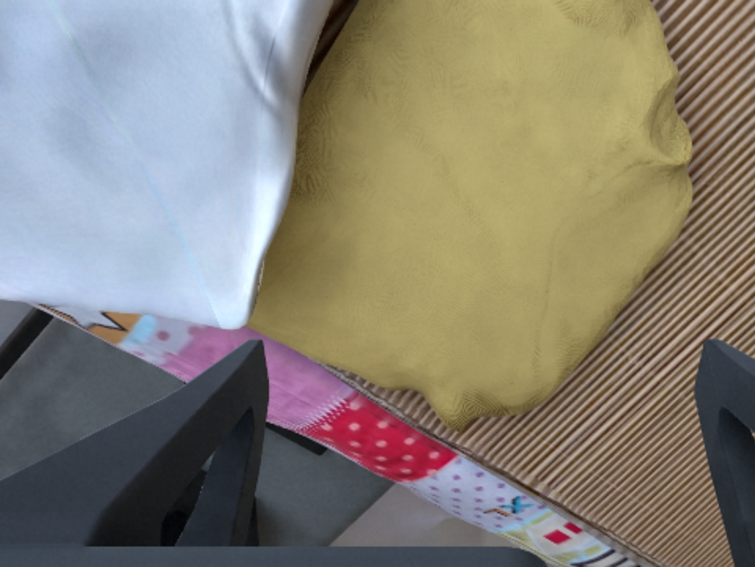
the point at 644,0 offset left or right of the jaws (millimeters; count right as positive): +95
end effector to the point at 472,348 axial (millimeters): 255
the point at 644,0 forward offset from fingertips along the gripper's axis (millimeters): 294
